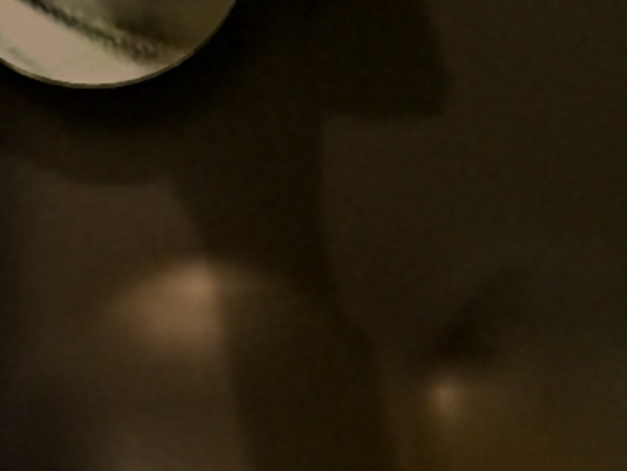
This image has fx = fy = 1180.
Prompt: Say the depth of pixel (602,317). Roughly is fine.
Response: 0.29 m.

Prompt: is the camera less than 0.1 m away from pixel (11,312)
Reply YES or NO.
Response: NO.

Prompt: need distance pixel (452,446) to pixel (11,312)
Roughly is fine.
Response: 0.10 m.

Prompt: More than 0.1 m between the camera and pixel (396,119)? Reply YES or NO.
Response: YES.

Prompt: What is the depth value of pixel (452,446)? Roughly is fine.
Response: 0.27 m.

